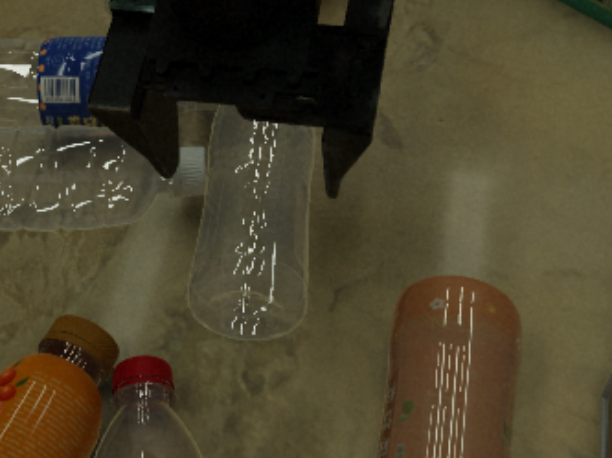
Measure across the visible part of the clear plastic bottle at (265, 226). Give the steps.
Actual span ≈ 6.0 cm
Opposite edges: (202, 217), (308, 233)
Span in pixels = √((308 - 202)² + (233 - 217)²) = 107 px
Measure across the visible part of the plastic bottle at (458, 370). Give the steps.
Actual span ≈ 6.3 cm
Opposite edges: (388, 363), (517, 377)
Span in pixels = √((517 - 388)² + (377 - 363)²) = 130 px
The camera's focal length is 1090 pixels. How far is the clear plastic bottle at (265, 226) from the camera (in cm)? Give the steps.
Depth = focal length × actual span / span in pixels = 1090 × 6.0 / 107 = 61.1 cm
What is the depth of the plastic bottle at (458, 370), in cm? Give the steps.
Depth = focal length × actual span / span in pixels = 1090 × 6.3 / 130 = 52.8 cm
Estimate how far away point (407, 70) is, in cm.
74.8
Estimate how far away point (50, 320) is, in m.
0.63
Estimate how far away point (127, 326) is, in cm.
62.6
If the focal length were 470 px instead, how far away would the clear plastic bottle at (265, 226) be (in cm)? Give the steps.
Depth = focal length × actual span / span in pixels = 470 × 6.0 / 107 = 26.4 cm
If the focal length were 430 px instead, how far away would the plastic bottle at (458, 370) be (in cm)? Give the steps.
Depth = focal length × actual span / span in pixels = 430 × 6.3 / 130 = 20.8 cm
